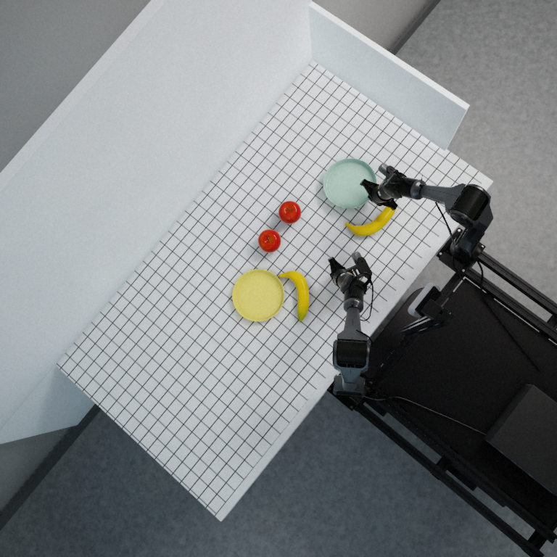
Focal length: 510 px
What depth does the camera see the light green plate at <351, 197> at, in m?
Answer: Around 1.8 metres
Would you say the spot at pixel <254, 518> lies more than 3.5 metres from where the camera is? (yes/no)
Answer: No
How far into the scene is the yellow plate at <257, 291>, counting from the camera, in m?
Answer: Around 1.8 metres
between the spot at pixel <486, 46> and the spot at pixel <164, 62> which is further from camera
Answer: The spot at pixel <486, 46>
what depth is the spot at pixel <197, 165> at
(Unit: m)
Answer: Around 1.7 metres
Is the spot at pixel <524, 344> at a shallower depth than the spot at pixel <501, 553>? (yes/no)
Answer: Yes
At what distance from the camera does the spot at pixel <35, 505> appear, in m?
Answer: Around 2.5 metres
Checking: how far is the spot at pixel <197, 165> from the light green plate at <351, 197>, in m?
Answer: Around 0.5 metres
